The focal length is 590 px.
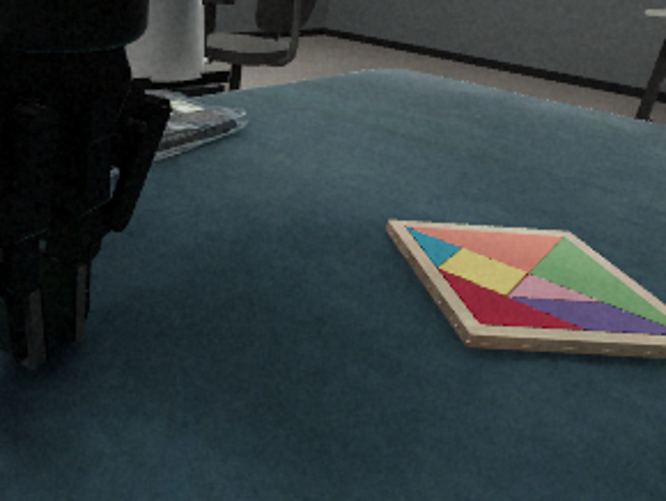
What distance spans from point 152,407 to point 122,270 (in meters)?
0.099

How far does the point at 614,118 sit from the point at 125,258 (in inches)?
27.51

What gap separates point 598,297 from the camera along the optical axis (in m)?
0.347

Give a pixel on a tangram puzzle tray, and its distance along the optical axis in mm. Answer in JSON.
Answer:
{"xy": [478, 338], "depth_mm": 293}

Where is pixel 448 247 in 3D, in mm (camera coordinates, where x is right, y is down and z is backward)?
(61, -4, -369)

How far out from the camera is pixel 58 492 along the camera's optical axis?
175mm

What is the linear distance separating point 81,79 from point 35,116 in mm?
30

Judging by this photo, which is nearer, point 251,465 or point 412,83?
point 251,465

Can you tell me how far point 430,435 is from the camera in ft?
0.780

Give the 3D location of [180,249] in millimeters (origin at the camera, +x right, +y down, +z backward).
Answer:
(-88, -1, -321)

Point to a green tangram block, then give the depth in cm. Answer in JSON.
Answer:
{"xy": [561, 272], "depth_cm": 36.6}

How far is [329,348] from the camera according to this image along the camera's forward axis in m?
0.271

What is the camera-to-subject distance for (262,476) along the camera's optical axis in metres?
0.201

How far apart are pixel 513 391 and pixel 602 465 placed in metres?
0.039

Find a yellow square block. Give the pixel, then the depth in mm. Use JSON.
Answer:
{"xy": [465, 267], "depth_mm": 349}

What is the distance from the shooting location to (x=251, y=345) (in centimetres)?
26.0

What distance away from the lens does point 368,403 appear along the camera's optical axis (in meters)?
0.245

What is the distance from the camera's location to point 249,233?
35.4cm
